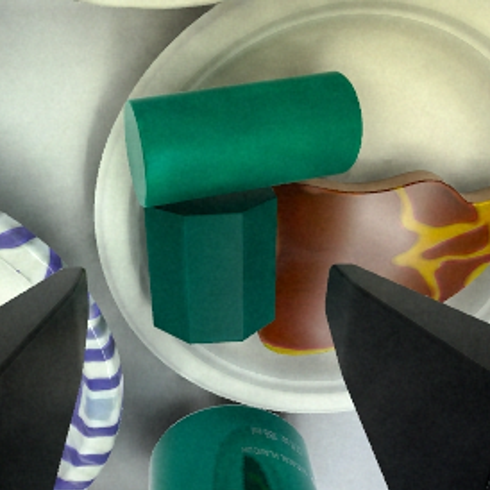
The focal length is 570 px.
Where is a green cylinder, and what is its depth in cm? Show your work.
Location: (276, 113)
Edge pixels: (127, 155), (361, 116)
Span in the image = √((361 − 127)² + (155 − 116)²) = 237 px
Real span ≈ 6.3 cm
Distance from the camera = focal length × real span / span in the image = 570 × 6.3 / 237 = 15.2 cm
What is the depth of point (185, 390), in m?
0.233
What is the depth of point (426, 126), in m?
0.181
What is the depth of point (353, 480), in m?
0.255
